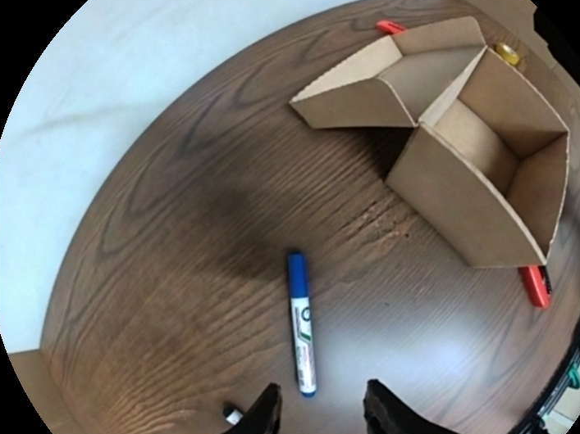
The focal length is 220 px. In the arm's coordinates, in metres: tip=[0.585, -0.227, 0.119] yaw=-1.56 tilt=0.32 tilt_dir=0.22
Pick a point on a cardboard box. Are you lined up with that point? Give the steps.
Cardboard box: at (505, 187)
Going straight down, the gripper lands at: (324, 324)
Offset right in the picture ≈ 0.231 m
Offset up in the picture ≈ 0.142 m
Picture right, in the arm's axes = (cos(yaw), sin(yaw)) = (cos(-1.56), sin(-1.56)) = (0.011, -1.000)
Picture up, in the arm's axes = (-sin(yaw), cos(yaw)) = (1.000, 0.011)
Move = offset right × picture right + offset up × picture up = 0.231 × (0.011, -1.000) + 0.142 × (1.000, 0.011) = (0.145, -0.229) m
Goal = tip + move = (0.585, -0.227) + (0.145, -0.229) = (0.730, -0.456) m
Distance to move = √(0.145² + (-0.229)²) = 0.271 m
Lined up (within 0.02 m)? 0.271 ≥ 0.02, so no
